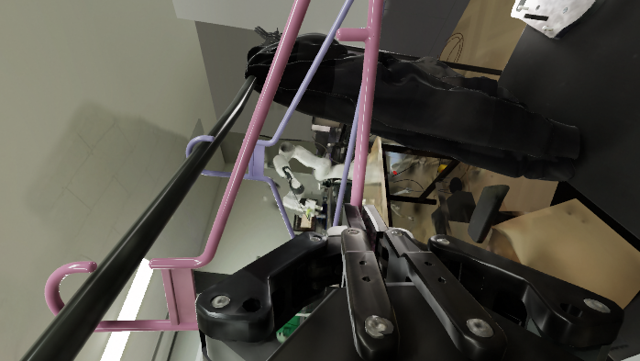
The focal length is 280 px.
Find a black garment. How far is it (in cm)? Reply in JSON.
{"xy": [424, 120], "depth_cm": 62.8}
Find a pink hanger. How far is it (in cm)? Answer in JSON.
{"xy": [177, 299], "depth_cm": 18.2}
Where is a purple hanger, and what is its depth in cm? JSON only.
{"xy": [257, 174], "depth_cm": 35.6}
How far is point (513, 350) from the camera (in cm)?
7.1
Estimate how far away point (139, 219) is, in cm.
23.1
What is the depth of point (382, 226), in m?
0.140
